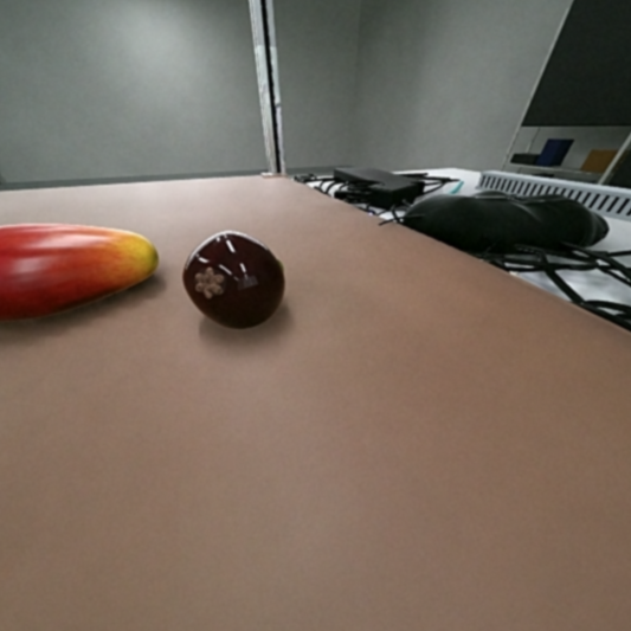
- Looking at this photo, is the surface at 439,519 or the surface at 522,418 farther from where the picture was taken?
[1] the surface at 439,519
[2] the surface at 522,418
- [2] the surface at 522,418
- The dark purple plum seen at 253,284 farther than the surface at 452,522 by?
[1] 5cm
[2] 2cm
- [1] 5cm
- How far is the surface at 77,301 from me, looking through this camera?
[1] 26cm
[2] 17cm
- [2] 17cm
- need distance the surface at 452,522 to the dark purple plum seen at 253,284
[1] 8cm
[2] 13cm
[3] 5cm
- [2] 13cm
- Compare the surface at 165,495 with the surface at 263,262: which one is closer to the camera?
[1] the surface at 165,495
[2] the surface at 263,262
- [1] the surface at 165,495
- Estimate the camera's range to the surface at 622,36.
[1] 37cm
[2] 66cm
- [1] 37cm
